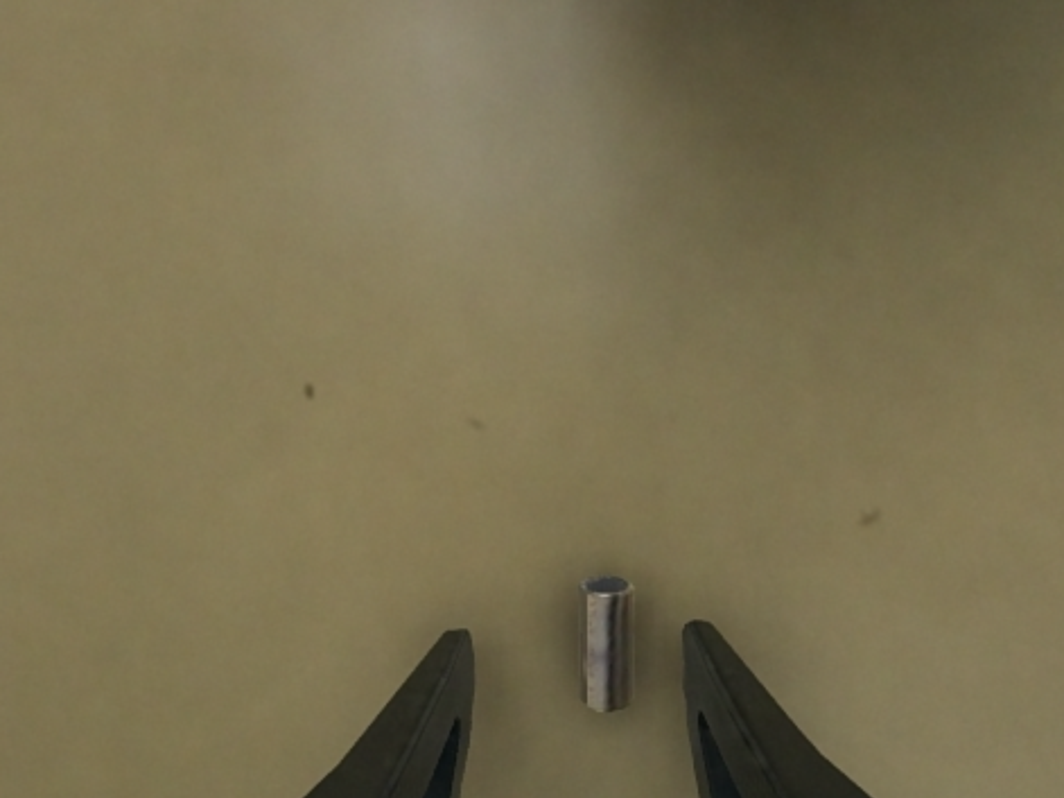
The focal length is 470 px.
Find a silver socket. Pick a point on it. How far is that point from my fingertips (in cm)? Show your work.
Where the fingertips would meet: at (577, 646), depth: about 9.7 cm
Silver socket: at (595, 616), depth: about 9.9 cm
Ahead = object depth - fingertip depth = 9.9 - 9.7 = 0.2 cm
Right of the fingertips: about 0.4 cm
Down from the fingertips: about -0.5 cm
Total distance = sqrt(ahead^2 + right^2 + down^2) = sqrt(0.2^2 + 0.4^2 + (-0.5)^2) = 0.7 cm
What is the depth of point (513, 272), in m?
0.11
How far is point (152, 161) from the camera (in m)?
0.11
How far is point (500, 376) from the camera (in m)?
0.11
